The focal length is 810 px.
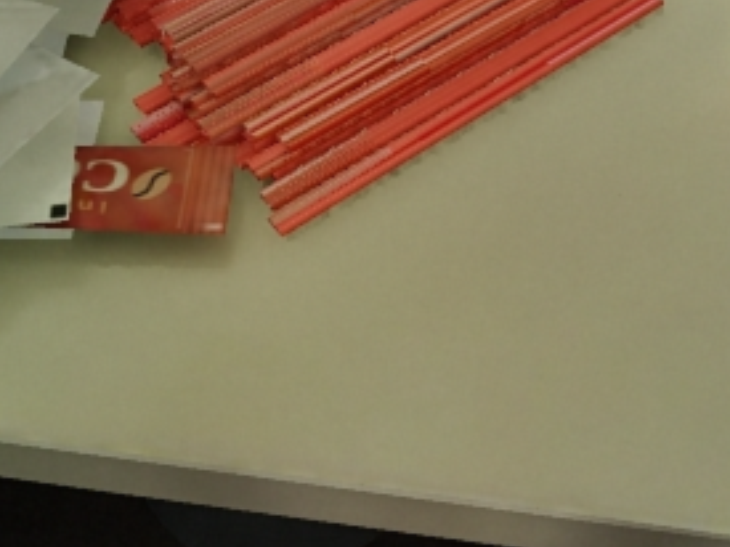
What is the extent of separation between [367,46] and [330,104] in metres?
0.02

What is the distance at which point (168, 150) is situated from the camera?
0.652 ft

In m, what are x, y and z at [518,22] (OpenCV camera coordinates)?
(0.042, -0.066, 0.220)

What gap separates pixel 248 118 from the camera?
20.6cm

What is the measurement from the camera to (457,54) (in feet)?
0.70

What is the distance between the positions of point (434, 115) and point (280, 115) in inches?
1.55

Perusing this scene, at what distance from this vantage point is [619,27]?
22.4cm

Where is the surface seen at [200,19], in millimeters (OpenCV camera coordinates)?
(-41, -65, 219)

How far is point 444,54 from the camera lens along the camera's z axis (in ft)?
0.70

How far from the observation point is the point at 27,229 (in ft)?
0.65

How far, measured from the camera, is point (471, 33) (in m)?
0.22

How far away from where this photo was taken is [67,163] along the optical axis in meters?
0.19
